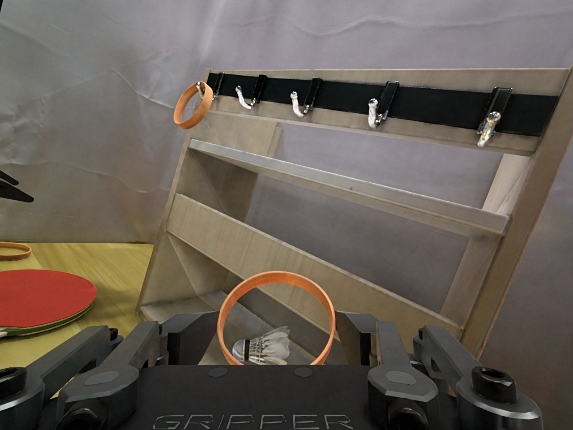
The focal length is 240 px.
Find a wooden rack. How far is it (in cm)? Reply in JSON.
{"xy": [214, 232], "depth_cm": 31.9}
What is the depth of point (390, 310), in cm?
20.1
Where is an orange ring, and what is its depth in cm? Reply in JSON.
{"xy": [271, 275], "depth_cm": 16.8}
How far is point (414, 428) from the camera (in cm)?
3.5
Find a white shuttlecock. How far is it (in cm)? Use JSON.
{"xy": [275, 341], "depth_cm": 33.1}
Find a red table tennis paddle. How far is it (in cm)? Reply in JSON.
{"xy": [22, 316], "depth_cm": 29.3}
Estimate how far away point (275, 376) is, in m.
0.054
